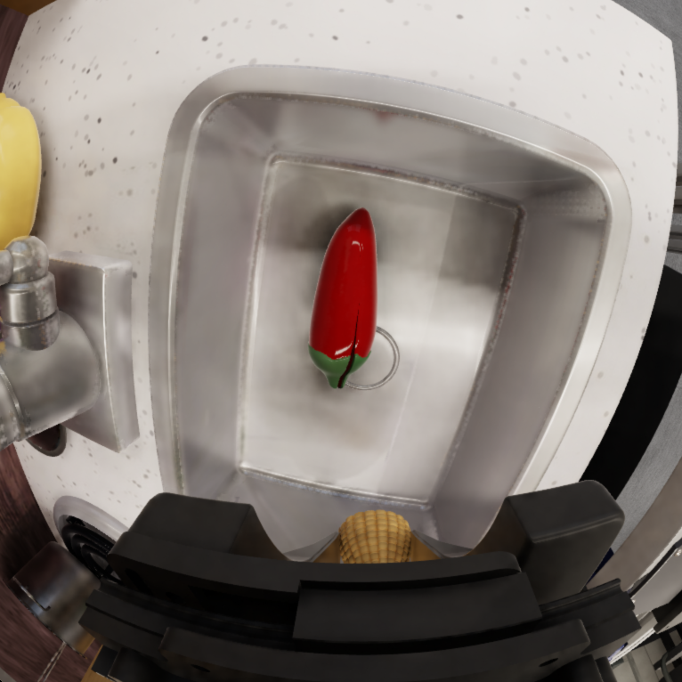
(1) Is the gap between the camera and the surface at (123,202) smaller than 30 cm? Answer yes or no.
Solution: Yes
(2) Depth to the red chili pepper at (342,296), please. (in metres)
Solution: Around 0.15 m
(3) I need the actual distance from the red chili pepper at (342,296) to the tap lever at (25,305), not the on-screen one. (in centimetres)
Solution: Around 13 cm
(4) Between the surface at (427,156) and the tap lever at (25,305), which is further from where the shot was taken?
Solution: The surface at (427,156)
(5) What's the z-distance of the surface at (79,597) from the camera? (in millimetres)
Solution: Around 156 mm
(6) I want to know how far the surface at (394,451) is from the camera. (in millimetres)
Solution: Around 209 mm
